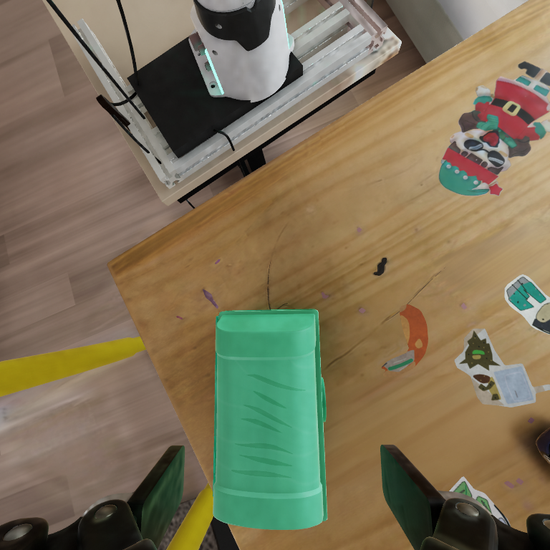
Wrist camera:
Query: How big is the sideways gap from the hand to the green box at 248,396, and which way?
Result: 0.8 inches to the left
Query: How big is the sideways gap from the hand to the point at 398,87, and which way?
Options: 5.2 inches to the left | 5.2 inches to the right
Result: 5.2 inches to the right
Query: How big is the sideways gap from the hand to the point at 494,194, and which way?
Options: 8.4 inches to the right | 8.4 inches to the left
Result: 8.4 inches to the right
Query: How big is the sideways gap from the hand to the point at 268,285, and which way?
Result: 0.4 inches to the left
Query: How far forward is the green box at 248,396, measured from the fingertips along where the gripper points?
Options: 1.4 inches | 0.3 inches | 0.6 inches
Result: 1.4 inches
